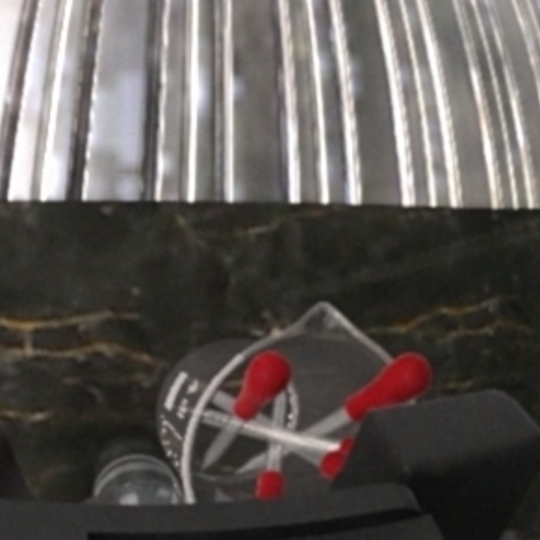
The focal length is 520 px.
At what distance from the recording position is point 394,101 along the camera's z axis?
34.2cm

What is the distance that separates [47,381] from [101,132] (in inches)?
5.39

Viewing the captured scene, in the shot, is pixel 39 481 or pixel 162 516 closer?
pixel 162 516

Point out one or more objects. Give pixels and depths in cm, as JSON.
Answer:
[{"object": "red topped dropper", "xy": [277, 431], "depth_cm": 19.1}]

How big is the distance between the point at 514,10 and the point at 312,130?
26.6 centimetres

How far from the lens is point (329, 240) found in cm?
29.7

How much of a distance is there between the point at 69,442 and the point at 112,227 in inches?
4.51

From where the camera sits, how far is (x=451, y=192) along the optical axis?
1.134ft

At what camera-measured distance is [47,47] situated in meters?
0.259

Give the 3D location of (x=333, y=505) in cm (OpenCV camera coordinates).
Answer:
(0.6, 2.0, 4.0)

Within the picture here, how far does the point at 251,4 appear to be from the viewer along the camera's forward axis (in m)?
0.306

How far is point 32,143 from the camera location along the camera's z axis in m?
0.250

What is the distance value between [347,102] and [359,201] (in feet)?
0.230

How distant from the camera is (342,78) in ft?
1.085

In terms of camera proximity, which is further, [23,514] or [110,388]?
[110,388]

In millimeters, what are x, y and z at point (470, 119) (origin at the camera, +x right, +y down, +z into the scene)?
(151, -104, 350)

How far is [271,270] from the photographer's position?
28.3 cm
